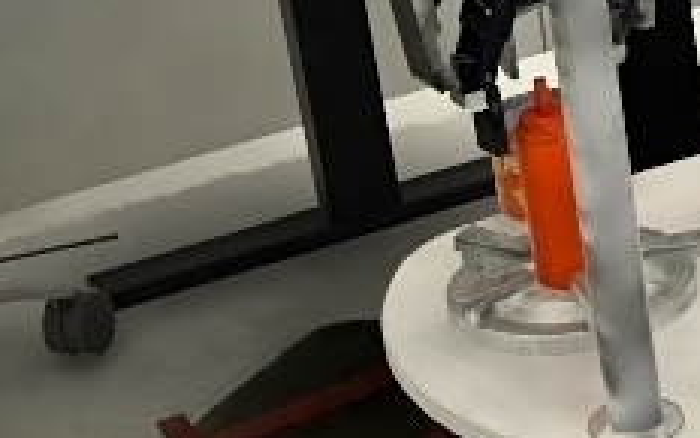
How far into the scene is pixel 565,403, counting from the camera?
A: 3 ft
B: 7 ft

A

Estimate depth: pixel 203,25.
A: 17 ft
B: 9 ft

B

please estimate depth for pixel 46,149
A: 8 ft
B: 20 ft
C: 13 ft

A

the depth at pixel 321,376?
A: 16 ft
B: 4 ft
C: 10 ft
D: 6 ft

D

